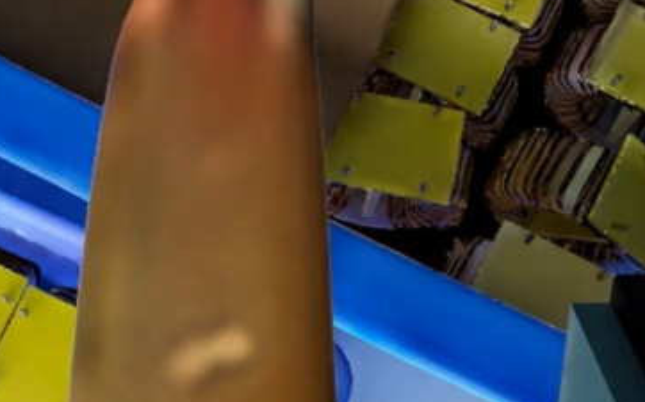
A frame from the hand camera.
Q1. i need the depth for the surface at <483, 79>
Round it. Use a full sentence.
A1. From where the picture was taken, the surface at <483, 79> is about 0.29 meters away.

Q2. i need the depth for the surface at <398, 59>
Round it. Use a full sentence.
A2. From where the picture was taken, the surface at <398, 59> is about 0.29 meters away.

Q3. i need the depth for the surface at <469, 16>
Round it. Use a full sentence.
A3. From where the picture was taken, the surface at <469, 16> is about 0.29 meters away.

Q4. i need the depth for the surface at <608, 237>
Round it. Use a full sentence.
A4. From where the picture was taken, the surface at <608, 237> is about 0.28 meters away.

Q5. i need the depth for the surface at <398, 276>
Round it. Use a full sentence.
A5. From where the picture was taken, the surface at <398, 276> is about 0.24 meters away.

Q6. i need the depth for the surface at <198, 296>
Round it. Use a full sentence.
A6. From where the picture was taken, the surface at <198, 296> is about 0.12 meters away.

Q7. distance camera the surface at <574, 381>
Round it. Use a full sentence.
A7. The range from the camera to the surface at <574, 381> is 0.08 meters.

